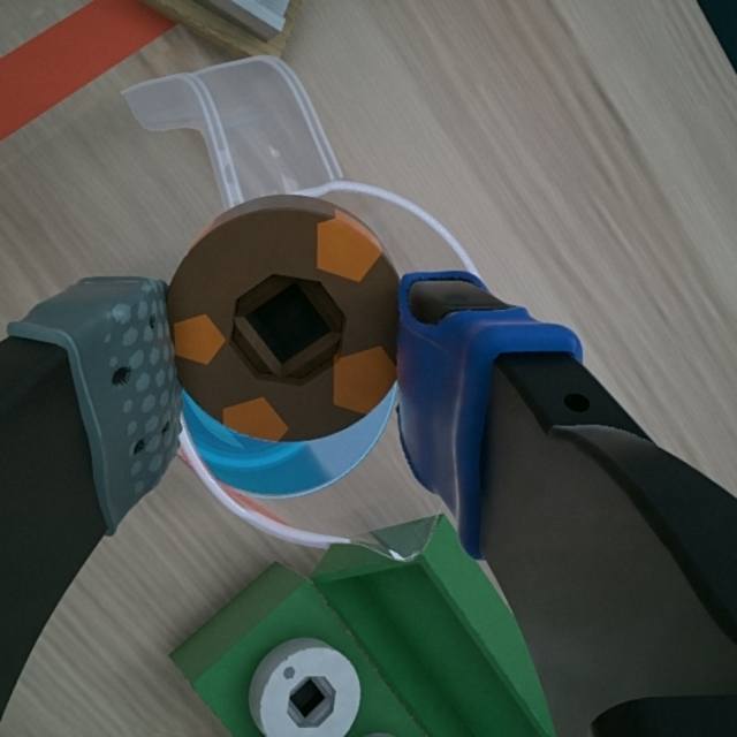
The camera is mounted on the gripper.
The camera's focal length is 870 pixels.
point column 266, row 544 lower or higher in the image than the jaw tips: lower
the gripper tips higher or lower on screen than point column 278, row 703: higher
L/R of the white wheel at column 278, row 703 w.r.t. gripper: left
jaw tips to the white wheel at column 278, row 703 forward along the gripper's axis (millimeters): 39
